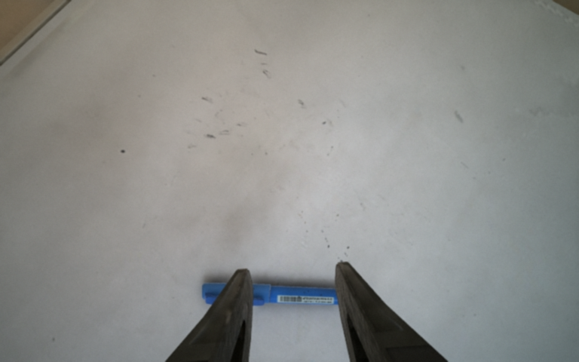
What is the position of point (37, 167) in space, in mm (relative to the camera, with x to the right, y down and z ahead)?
(-233, -12, 195)

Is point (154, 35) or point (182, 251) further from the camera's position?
point (154, 35)

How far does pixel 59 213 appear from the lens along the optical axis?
0.617 ft

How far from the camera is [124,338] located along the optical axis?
172mm

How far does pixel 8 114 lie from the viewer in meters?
0.203

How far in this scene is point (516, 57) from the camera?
0.678ft

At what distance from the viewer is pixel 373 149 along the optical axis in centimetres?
19.4

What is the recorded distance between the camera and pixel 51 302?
0.177 meters

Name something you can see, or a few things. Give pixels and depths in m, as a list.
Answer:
- blue pen (319, 297): 0.164 m

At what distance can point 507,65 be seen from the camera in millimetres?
205

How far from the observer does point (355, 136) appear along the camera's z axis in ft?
0.644

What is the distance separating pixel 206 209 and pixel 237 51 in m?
0.157

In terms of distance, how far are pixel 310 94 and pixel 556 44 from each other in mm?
248

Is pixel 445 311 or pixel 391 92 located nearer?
pixel 445 311

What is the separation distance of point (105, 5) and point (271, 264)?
0.312m

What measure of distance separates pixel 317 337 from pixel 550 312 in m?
0.191

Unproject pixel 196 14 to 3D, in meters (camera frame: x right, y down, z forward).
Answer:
(-0.096, -0.171, 0.218)
